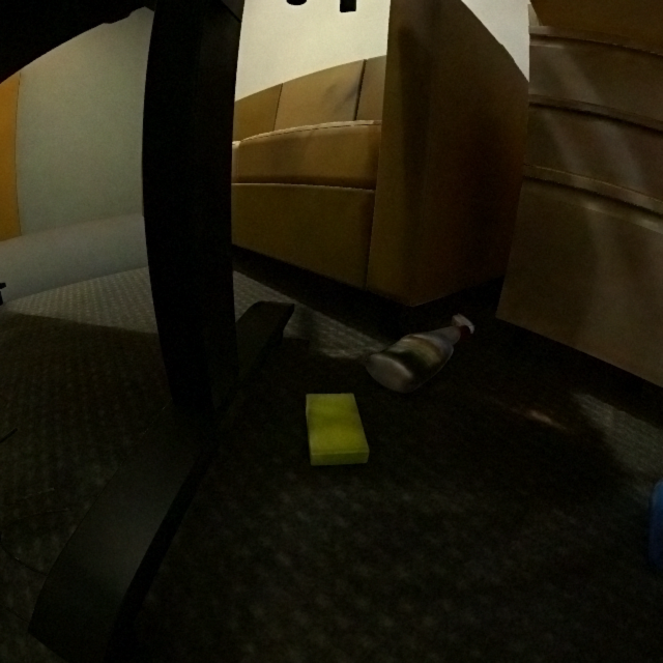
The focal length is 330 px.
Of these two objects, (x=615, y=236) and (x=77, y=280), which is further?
(x=77, y=280)

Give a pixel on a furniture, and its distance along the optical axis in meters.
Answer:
(571, 77), 0.337 meters

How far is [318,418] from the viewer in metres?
0.41

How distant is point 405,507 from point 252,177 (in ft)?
2.87

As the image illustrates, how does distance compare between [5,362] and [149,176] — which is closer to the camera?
[149,176]

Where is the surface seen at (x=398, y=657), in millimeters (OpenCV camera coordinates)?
(53, 259, 170)

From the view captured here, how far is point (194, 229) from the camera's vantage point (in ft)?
0.78

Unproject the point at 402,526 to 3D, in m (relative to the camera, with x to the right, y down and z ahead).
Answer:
(0.072, 0.199, 0.294)

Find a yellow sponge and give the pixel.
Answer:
(332, 421)

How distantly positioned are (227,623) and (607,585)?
14.82 inches

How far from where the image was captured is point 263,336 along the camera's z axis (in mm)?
475

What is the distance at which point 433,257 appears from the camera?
0.54 m

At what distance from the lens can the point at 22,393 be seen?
0.40 meters

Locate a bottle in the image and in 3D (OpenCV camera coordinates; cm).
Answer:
[404,365], at (10.8, 5.0, 48.4)

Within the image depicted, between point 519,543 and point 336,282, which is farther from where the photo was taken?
point 336,282

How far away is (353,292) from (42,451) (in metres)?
0.80

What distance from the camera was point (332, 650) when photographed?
17.8cm

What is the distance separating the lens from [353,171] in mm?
597

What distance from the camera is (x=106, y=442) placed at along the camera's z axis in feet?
1.15

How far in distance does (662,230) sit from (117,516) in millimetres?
767
